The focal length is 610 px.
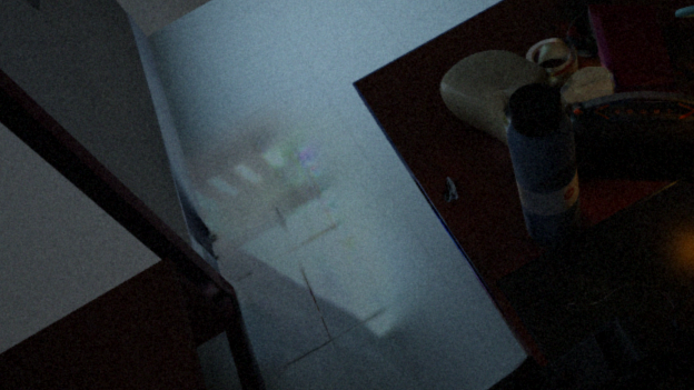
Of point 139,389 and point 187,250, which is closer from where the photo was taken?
point 139,389

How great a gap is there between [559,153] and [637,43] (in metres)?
0.476

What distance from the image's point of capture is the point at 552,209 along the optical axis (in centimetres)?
94.1

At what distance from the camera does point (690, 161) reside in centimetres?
98.0

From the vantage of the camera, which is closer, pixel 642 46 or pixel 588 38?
pixel 642 46

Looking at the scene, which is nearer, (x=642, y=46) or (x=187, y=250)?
(x=642, y=46)

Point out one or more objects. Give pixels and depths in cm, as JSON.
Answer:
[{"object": "black portable loudspeaker", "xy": [602, 137], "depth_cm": 100.9}]

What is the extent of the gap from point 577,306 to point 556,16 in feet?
2.331

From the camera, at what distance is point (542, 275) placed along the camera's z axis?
1.013 metres

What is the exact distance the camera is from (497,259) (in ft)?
3.474

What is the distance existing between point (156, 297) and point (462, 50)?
109.1cm

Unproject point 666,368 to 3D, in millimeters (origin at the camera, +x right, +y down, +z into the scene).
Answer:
(366, 198, 690)

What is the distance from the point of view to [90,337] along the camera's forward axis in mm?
1778

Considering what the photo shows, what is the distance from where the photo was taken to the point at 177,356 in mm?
1633

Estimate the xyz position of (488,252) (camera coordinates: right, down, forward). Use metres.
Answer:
(0.250, 0.102, 1.073)

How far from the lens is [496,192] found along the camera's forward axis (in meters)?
1.139

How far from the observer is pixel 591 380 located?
731 millimetres

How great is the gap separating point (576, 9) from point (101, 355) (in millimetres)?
1514
